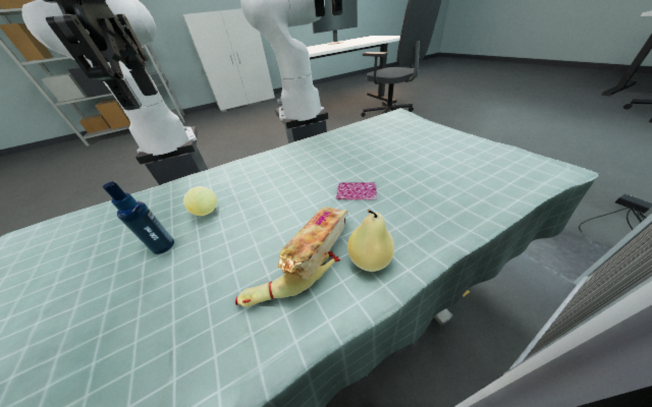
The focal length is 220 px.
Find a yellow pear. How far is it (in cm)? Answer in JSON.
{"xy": [365, 242], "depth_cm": 31.6}
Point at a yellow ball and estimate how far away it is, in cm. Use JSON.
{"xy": [206, 201], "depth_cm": 46.0}
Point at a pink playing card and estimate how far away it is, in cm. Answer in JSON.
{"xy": [369, 188], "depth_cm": 49.7}
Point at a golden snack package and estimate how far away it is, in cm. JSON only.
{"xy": [317, 230], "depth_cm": 34.3}
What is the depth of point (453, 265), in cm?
33.6
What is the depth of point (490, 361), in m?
0.804
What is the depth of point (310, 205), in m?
0.488
